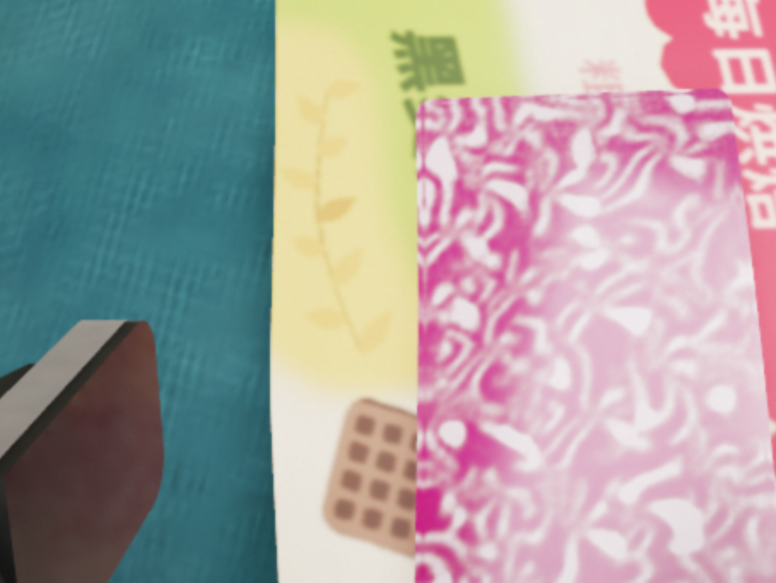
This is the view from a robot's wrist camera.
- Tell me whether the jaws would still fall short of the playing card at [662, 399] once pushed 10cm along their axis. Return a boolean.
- False
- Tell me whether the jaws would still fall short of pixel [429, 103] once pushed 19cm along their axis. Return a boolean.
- False
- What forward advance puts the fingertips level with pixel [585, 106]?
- 7.7cm
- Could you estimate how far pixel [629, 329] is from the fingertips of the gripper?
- 5.9cm
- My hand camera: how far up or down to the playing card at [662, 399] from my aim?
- 2.4cm down
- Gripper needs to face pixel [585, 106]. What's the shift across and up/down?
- 1.5cm to the right, 1.9cm up
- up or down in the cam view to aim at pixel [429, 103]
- Up
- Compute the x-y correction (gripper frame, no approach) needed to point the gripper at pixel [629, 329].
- 2.1cm to the right, 1.4cm down
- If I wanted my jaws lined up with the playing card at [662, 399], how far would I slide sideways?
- 2.6cm to the right
